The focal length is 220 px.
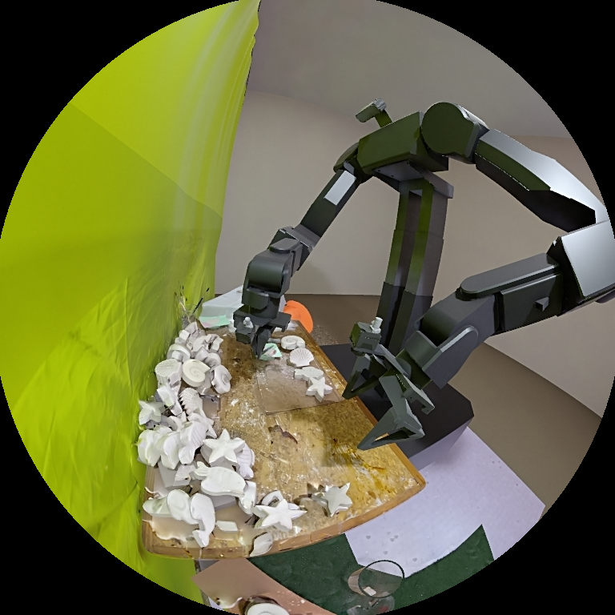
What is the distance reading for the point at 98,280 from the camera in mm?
157

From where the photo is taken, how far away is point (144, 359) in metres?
0.356

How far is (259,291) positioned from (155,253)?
22.7cm

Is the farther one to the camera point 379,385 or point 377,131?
point 379,385

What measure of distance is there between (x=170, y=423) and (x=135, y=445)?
8.5 centimetres

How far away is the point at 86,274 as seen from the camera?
0.434 ft

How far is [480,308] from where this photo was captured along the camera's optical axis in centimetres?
19.7

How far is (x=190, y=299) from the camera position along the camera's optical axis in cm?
89.2

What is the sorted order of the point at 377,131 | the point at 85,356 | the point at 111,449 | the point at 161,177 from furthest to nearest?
the point at 377,131, the point at 161,177, the point at 111,449, the point at 85,356

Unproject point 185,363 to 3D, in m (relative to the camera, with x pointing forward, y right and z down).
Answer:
(0.441, -0.285, 0.132)

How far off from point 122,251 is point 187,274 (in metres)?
0.631

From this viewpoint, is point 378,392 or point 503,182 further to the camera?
point 378,392

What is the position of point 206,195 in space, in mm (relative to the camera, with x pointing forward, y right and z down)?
(786, -440, -485)

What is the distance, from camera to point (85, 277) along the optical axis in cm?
13.0

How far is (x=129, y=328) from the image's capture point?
0.878ft

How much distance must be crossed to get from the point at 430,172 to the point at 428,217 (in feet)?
0.393

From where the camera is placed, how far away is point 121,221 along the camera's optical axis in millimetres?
182
